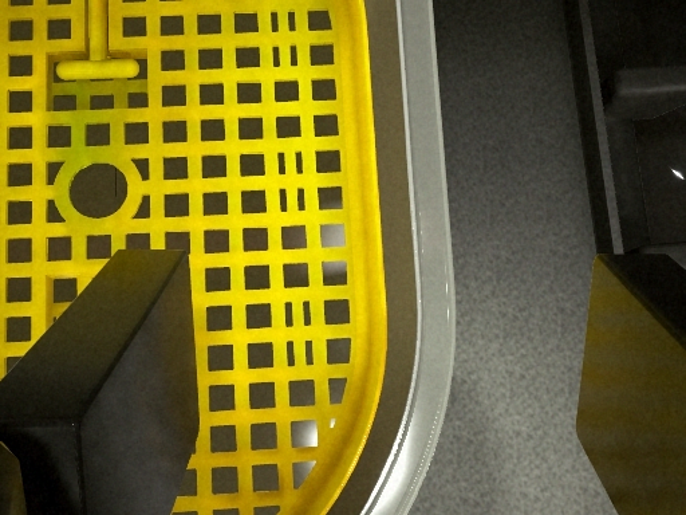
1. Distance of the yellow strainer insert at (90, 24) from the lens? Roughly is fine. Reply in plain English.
That's 24 cm.
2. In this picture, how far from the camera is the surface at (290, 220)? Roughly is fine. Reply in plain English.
Its depth is about 23 cm.
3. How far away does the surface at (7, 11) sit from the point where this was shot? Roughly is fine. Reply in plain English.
24 cm or so.
